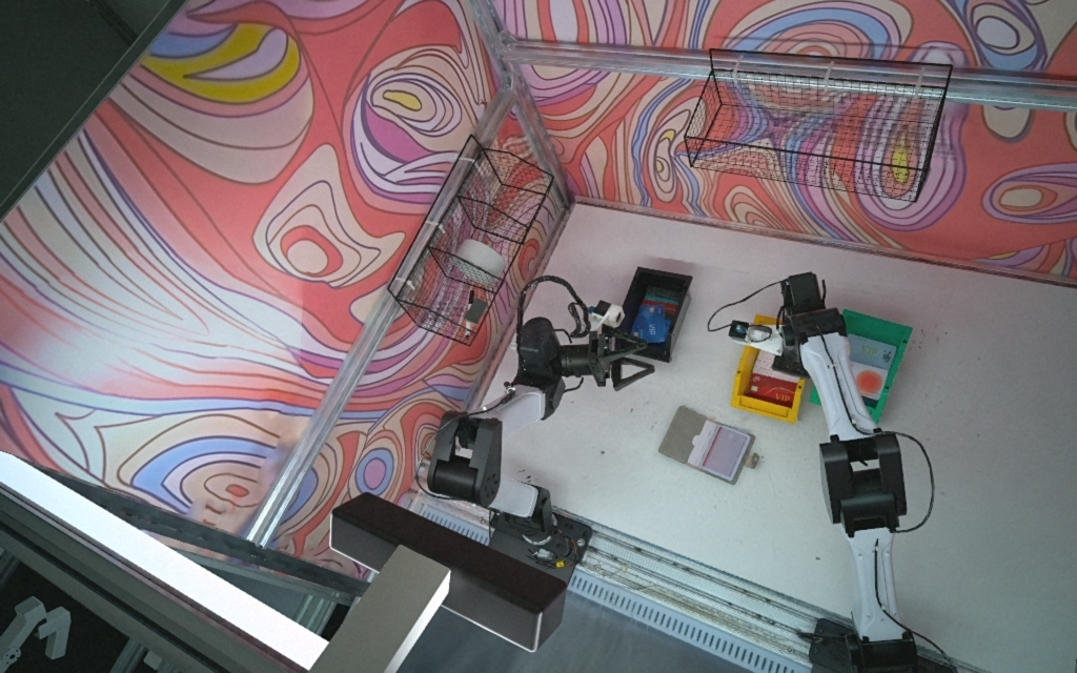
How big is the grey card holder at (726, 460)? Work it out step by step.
True size ~ 17.8 cm
Edge pixels: (668, 428), (756, 465)
Size in the image = sqrt((756 - 668)**2 + (465 - 428)**2) = 95 px
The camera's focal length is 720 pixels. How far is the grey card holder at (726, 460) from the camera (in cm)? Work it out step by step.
Distance from the camera = focal length * true size / size in the image = 720 * 17.8 / 95 = 134.9 cm
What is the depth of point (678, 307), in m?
1.438
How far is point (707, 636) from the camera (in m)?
1.219
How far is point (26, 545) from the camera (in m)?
0.500
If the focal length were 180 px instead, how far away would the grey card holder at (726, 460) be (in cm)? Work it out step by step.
Distance from the camera = focal length * true size / size in the image = 180 * 17.8 / 95 = 33.7 cm
